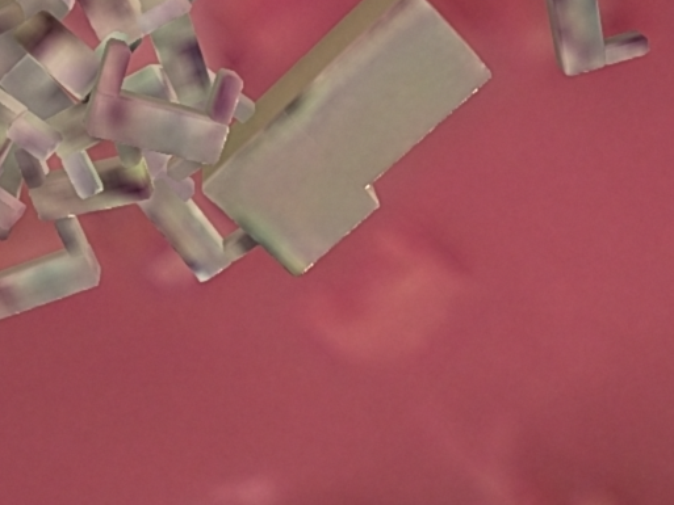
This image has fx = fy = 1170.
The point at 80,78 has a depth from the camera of 0.09 m.
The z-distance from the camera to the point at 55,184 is 0.10 m.
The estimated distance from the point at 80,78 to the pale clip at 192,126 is 0.01 m.
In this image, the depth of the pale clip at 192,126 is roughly 0.09 m.
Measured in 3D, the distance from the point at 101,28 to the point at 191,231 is 0.02 m.
